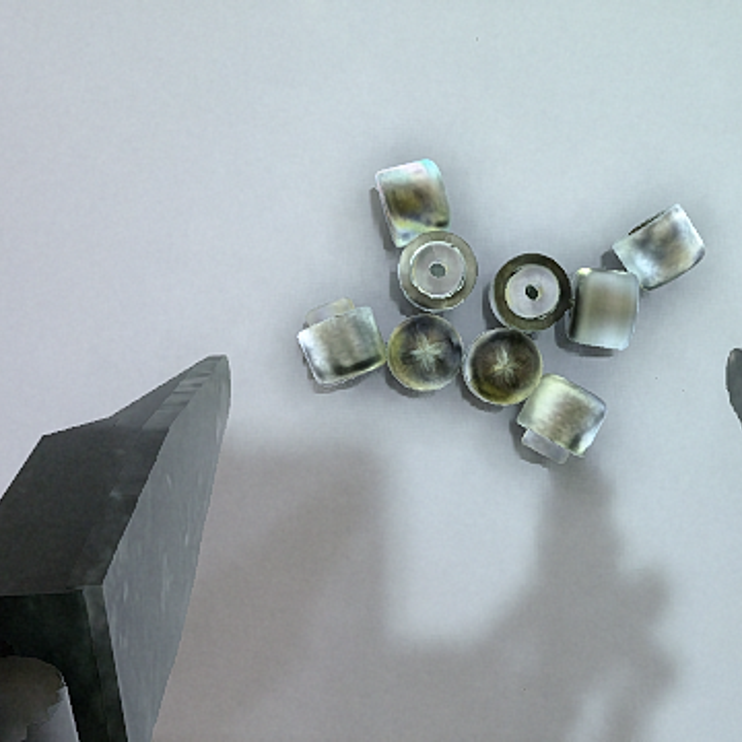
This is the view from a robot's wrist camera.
To aim the arm at the short silver cylinder at pixel (405,194), jog it 0.9 centimetres to the left and 0.9 centimetres up.
Lining the jaws up with the point at (522,363) requires a translation of 1.2 centimetres to the right and 2.1 centimetres down.
In this image, the point at (670,271) sits on the gripper's right.
The left/right gap between the gripper fingers and the short cylinder at pixel (444,250) measures 0.2 centimetres to the left.
From the fingertips, the distance to the point at (637,279) comes to 6.4 centimetres.
